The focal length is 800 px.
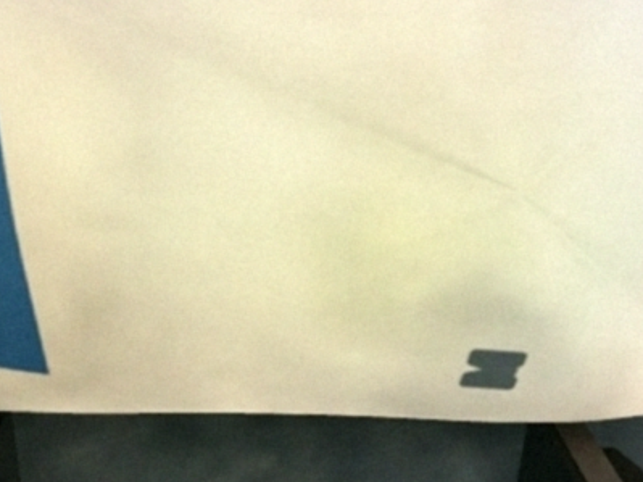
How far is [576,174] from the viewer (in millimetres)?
101

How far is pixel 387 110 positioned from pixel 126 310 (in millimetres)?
45

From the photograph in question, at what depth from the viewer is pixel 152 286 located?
0.107 metres

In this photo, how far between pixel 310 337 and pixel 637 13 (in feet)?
0.185

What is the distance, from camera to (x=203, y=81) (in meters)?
0.092

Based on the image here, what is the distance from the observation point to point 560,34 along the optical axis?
9.2cm

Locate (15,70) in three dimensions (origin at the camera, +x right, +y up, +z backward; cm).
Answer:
(-3.6, 2.0, -9.1)

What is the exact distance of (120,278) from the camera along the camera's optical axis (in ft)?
0.347

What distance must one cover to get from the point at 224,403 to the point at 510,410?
4.2 centimetres

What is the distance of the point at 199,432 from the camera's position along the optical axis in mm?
153

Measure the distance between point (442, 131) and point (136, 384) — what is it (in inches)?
2.31

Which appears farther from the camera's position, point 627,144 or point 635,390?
point 635,390

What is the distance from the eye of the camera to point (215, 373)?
0.116 meters

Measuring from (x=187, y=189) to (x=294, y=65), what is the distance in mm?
21

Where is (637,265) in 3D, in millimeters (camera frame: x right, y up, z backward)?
(40, -3, -110)

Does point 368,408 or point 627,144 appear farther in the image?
point 368,408

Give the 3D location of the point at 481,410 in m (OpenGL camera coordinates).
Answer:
(0.023, -0.025, -0.124)

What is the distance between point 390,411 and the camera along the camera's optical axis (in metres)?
0.124

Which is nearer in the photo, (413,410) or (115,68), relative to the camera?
(115,68)

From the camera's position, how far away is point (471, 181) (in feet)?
0.326
